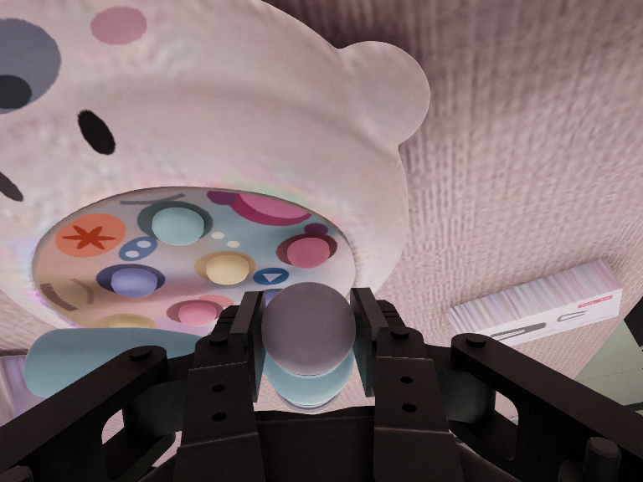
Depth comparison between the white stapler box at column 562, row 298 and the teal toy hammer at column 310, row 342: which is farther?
the white stapler box
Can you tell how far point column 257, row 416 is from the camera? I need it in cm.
approximately 8.6 centimeters
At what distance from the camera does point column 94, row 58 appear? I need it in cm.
approximately 12.2 centimeters
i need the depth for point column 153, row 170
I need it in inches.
approximately 5.4 inches
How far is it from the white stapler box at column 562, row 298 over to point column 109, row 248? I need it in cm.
approximately 31.9 centimeters
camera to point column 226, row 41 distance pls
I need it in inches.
approximately 5.0 inches
